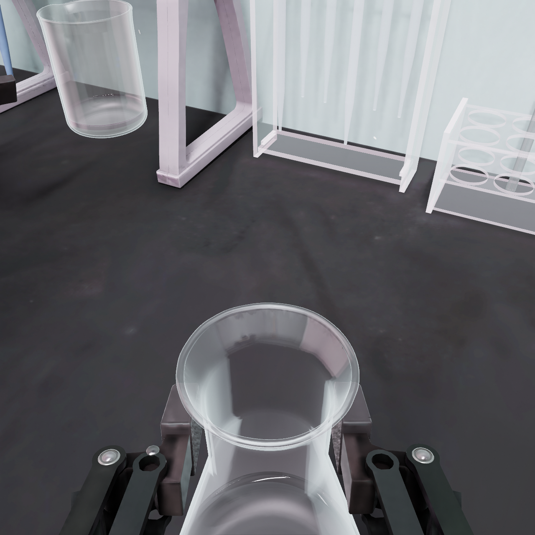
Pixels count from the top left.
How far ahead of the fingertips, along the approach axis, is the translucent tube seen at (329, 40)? Around 35.9 centimetres forward.
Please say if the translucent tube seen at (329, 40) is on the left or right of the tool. Confirmed: right.
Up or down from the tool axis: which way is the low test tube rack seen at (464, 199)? It's down in the gripper's frame.
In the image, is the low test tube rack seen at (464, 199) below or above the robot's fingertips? The low test tube rack seen at (464, 199) appears above the robot's fingertips in the image.
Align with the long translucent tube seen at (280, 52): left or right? That's right.
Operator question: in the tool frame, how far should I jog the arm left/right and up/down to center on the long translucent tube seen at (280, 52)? It's 1.2 centimetres to the right and 8.1 centimetres up in the gripper's frame.
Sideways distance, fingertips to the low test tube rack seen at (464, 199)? 17.1 centimetres to the right, more or less.
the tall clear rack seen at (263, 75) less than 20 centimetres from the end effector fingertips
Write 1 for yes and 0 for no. 0
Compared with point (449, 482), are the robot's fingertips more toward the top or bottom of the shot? The robot's fingertips are closer to the top edge than point (449, 482).
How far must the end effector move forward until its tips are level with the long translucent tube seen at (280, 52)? The long translucent tube seen at (280, 52): 38.5 centimetres.
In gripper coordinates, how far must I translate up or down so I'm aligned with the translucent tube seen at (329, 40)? Move the gripper 9.1 centimetres up.
